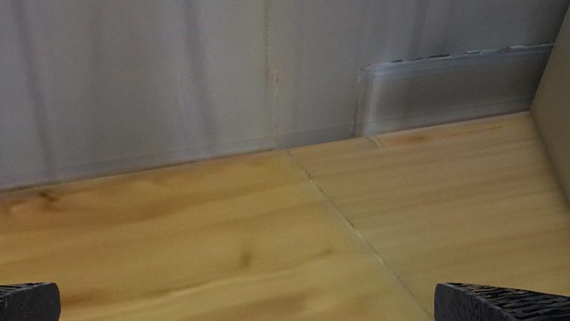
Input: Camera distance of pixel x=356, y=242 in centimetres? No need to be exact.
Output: 45 cm
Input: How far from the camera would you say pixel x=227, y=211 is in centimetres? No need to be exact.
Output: 47 cm
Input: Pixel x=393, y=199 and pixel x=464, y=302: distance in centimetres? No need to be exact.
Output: 35 cm
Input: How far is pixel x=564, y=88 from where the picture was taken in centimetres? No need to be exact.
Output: 50 cm
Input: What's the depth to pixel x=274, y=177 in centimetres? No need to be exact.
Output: 50 cm
